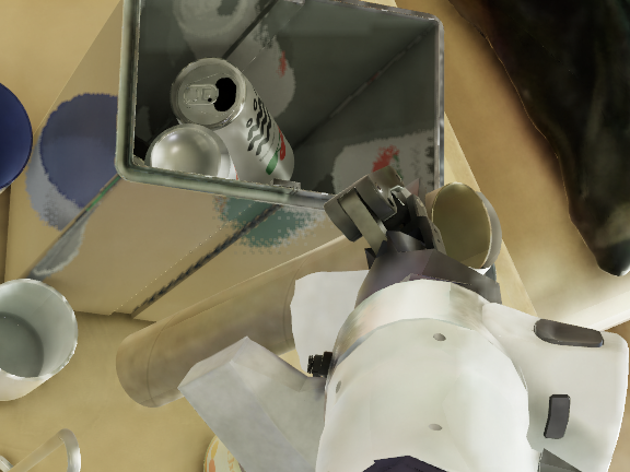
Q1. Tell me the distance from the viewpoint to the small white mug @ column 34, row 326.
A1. I'd say 1.69 meters.

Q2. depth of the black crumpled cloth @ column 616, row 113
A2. Depth: 2.26 meters.

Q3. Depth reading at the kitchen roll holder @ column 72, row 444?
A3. Approximately 1.36 meters.

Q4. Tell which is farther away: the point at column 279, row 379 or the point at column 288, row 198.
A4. Looks like the point at column 288, row 198.

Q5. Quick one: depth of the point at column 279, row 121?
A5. Roughly 1.66 meters.

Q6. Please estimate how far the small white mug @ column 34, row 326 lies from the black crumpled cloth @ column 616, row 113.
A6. Around 0.79 meters.

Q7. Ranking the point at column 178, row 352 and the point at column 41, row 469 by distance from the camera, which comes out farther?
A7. The point at column 41, row 469 sits farther back.

